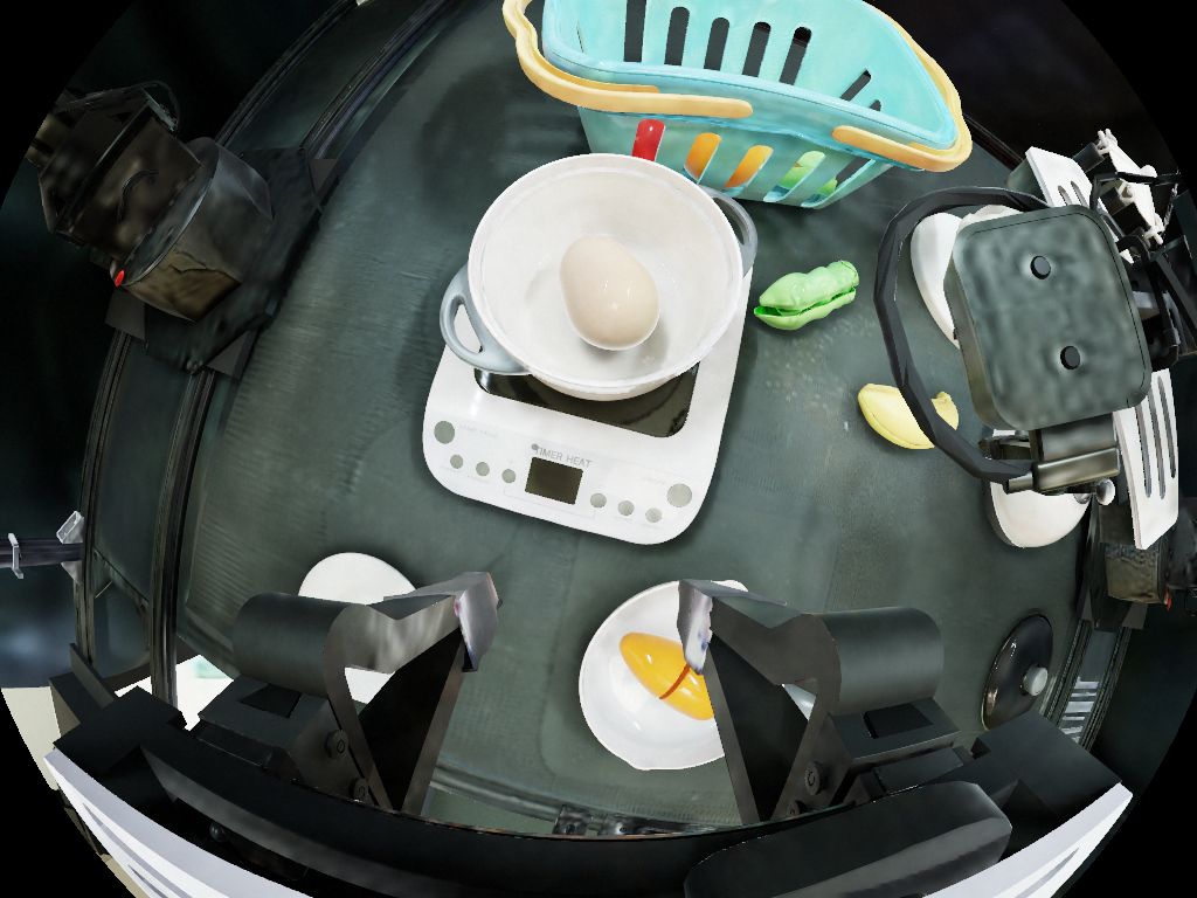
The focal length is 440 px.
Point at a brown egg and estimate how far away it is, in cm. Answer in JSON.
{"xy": [613, 315], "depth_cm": 18.2}
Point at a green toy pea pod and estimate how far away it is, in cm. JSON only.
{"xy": [837, 282], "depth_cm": 24.0}
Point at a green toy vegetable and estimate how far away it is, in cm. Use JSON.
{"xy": [796, 323], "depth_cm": 24.6}
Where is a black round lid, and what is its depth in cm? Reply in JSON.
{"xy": [1014, 676], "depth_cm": 22.7}
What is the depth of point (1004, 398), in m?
0.07
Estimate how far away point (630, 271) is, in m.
0.18
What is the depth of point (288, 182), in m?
0.24
